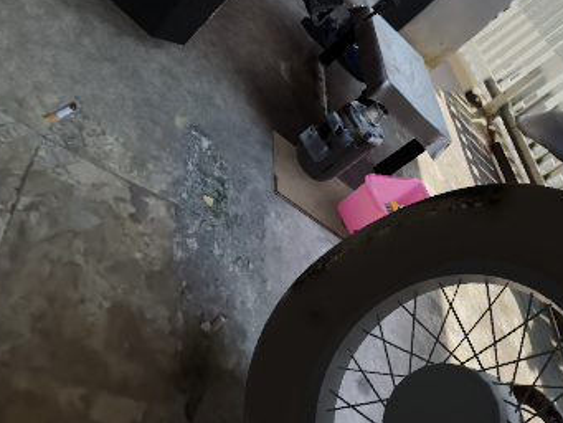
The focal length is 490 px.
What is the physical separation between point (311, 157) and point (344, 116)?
0.395ft

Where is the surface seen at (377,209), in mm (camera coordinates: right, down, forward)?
(208, -4, 1055)

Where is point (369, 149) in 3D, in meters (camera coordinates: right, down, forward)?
(0.188, -0.132, 1.038)

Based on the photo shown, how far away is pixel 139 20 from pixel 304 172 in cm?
49.1

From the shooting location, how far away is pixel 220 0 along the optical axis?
34.88 inches

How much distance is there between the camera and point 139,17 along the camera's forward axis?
0.88 metres

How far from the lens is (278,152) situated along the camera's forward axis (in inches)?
42.23

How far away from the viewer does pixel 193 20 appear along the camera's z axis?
910mm

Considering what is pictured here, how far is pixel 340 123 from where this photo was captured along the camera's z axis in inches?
39.64

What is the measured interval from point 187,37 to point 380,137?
0.46m

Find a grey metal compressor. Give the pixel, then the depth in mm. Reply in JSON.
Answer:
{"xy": [340, 146], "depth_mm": 1033}

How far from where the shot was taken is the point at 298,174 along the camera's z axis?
3.560 ft

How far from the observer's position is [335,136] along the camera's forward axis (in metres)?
1.01

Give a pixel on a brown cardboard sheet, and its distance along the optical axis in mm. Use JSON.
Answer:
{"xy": [319, 209], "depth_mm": 1075}

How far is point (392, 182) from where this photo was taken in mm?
1170
